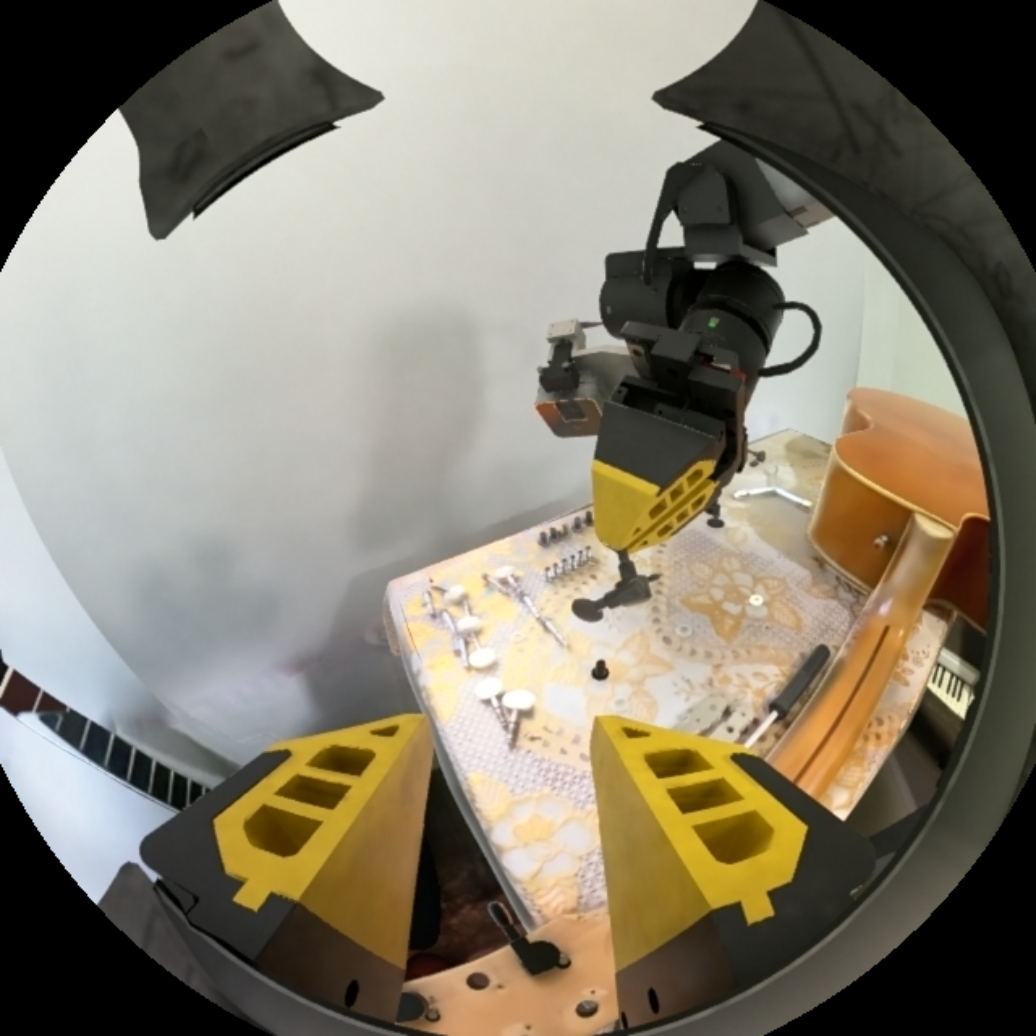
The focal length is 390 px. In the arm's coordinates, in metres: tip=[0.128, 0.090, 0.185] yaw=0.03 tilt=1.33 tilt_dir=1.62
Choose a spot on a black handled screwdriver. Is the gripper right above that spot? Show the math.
Black handled screwdriver: at (790, 695)
Spot straight below the gripper: (547, 845)
Gap right in the image ≈ 0.174 m
Gap up in the image ≈ 0.065 m
Image right, in the arm's axes = (cos(yaw), sin(yaw)) = (cos(0.03), sin(0.03)) = (1.000, 0.030)
Image up, in the arm's axes = (-sin(yaw), cos(yaw)) = (-0.030, 1.000)
Move = gap right × image right + gap up × image up = 0.174 × (1.000, 0.030) + 0.065 × (-0.030, 1.000) = (0.172, 0.070) m
Goal = tip + move = (0.128, 0.090) + (0.172, 0.070) = (0.300, 0.160) m
Length of the move = √(0.172² + 0.070²) = 0.186 m
Lined up (within 0.02 m)? 0.186 ≥ 0.02, so no
